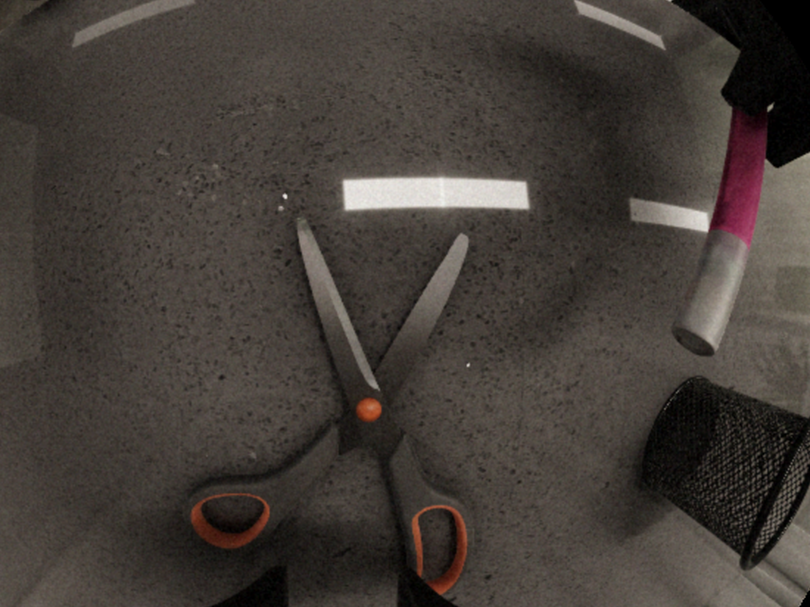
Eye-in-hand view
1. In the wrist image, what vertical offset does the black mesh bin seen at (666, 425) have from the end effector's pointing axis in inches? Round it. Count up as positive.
+2
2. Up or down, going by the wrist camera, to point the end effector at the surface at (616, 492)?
up
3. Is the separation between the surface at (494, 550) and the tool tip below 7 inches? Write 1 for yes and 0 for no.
1
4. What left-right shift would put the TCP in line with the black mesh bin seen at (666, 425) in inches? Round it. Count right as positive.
+8
